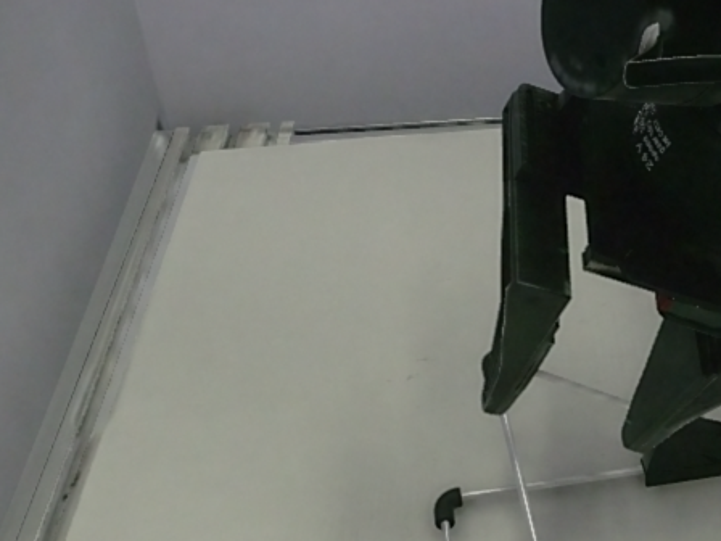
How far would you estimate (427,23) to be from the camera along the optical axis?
111.2 centimetres

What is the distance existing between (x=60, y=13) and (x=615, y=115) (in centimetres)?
48.1

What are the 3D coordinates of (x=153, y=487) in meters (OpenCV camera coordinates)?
(-0.106, 0.112, 0.789)

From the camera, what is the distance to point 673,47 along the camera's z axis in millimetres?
455

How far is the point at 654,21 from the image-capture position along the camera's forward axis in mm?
448

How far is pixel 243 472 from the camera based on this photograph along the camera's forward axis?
789 mm

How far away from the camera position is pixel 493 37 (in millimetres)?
1113

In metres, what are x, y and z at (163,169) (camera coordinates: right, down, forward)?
(-0.138, -0.070, 1.090)

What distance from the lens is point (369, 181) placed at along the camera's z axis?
1.017 m

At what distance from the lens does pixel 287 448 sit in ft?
2.626

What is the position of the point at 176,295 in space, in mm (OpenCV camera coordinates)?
(-111, 15, 933)

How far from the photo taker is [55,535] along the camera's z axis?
0.789 metres

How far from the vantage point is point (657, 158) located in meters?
0.535

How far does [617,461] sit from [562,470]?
0.093 feet
